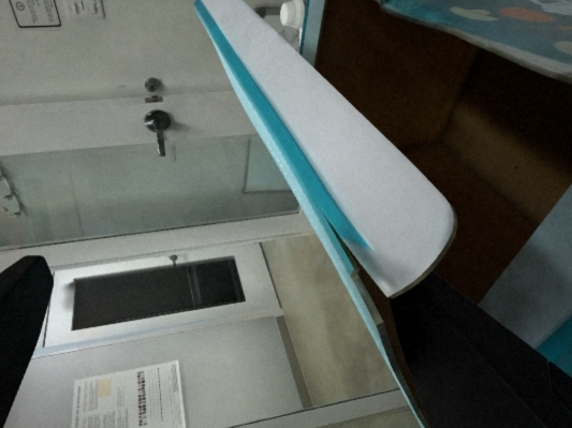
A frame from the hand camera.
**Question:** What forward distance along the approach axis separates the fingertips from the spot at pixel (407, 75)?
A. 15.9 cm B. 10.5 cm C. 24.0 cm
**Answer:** C.

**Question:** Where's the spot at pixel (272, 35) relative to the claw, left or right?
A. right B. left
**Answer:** A.

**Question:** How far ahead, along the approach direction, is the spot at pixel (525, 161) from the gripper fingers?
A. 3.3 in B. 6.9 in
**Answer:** B.

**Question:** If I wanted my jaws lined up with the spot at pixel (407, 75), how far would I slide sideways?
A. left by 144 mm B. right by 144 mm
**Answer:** B.

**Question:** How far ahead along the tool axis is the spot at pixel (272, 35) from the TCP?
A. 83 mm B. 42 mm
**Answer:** A.

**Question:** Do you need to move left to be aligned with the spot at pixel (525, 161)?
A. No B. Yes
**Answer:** A.

